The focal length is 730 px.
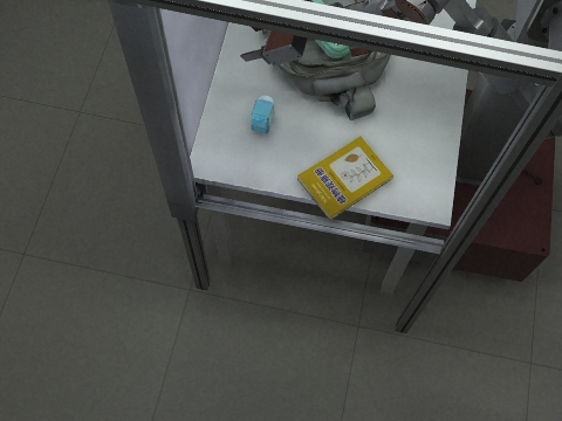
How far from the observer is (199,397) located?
2394 millimetres

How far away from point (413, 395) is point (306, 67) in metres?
1.16

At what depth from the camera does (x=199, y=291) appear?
2.54m

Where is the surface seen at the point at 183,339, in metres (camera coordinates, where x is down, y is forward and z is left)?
(0.438, 2.470, 0.331)

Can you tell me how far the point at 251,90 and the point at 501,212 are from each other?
0.93 metres

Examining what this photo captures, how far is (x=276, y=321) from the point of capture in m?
2.50

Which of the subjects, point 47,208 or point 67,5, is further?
point 67,5

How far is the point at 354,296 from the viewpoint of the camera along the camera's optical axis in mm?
2544

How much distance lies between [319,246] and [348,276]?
0.504ft

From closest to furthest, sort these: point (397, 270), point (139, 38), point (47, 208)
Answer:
point (139, 38)
point (397, 270)
point (47, 208)

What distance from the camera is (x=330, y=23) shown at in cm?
111.7

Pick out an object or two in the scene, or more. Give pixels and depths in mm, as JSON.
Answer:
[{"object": "yellow paperback book", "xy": [331, 186], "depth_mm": 1876}, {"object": "blue pencil sharpener", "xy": [266, 109], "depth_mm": 1893}]

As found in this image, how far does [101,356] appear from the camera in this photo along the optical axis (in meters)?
2.44

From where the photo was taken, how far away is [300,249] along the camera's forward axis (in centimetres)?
261.2

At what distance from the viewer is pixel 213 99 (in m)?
1.99

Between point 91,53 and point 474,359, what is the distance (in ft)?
6.18

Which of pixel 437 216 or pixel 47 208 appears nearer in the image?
pixel 437 216

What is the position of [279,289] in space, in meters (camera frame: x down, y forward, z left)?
(0.277, 2.550, 0.006)
